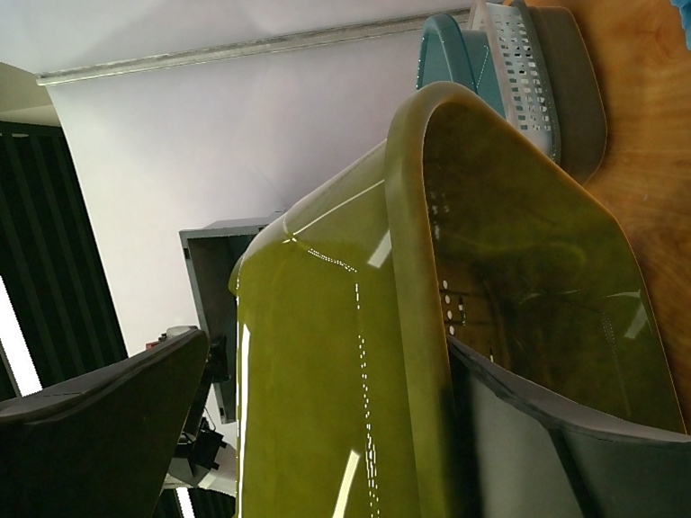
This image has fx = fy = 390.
From where the picture was taken, point (x=160, y=186) is about 89.8 centimetres away.
From the lens, point (x=98, y=395) is about 8.6 centimetres away.
Point (x=156, y=45) has a depth from the camera of 74.8 centimetres.
Point (x=576, y=370) lies at a distance from the dark grey container near (x=576, y=118) of about 26.3 centimetres.
